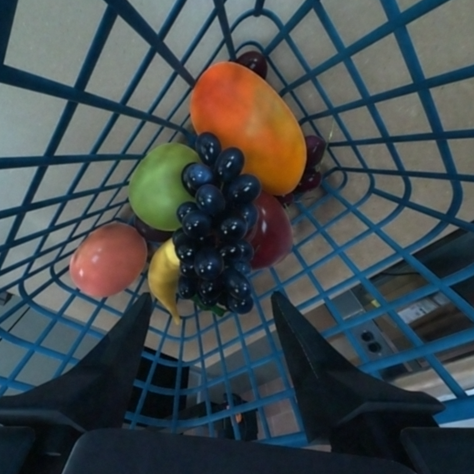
With respect to the gripper tips, the lateral displacement of the pink red fruit @ (101,272) is 9.6 centimeters to the left.
With respect to the gripper tips, the lateral displacement of the point at (70,291) is 14.8 centimeters to the left.
With respect to the gripper tips, the lateral displacement of the point at (422,101) is 9.7 centimeters to the right.
With respect to the gripper tips, the lateral displacement of the point at (250,430) is 7.0 centimeters to the right.
The scene depth at the pink red fruit @ (101,272) is 17.5 centimeters.
The fingertips would draw even with the point at (422,101) after a forward move of 2.5 centimeters.
